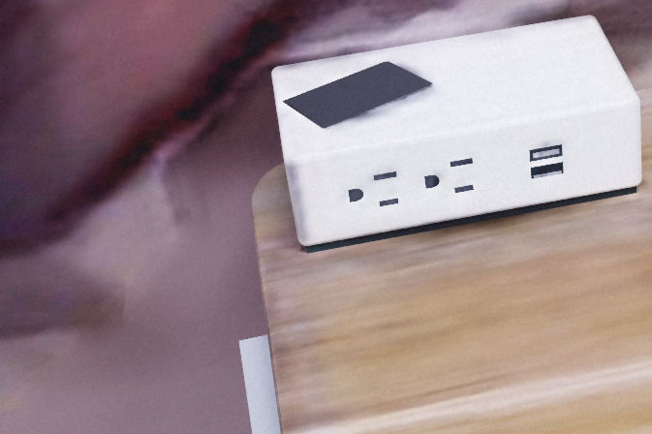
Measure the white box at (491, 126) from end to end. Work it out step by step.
True size ~ 14.0 cm
Edge pixels: (284, 161), (640, 101)
Apparent size = sqrt((640 - 284)**2 + (161 - 101)**2) = 361 px
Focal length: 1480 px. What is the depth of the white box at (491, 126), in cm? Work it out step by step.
Depth = focal length * true size / apparent size = 1480 * 14.0 / 361 = 57.4 cm
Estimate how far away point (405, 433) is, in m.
0.506
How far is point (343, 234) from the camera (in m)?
0.586
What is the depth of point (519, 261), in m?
0.577
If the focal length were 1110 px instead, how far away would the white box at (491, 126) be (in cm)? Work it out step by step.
Depth = focal length * true size / apparent size = 1110 * 14.0 / 361 = 43.0 cm
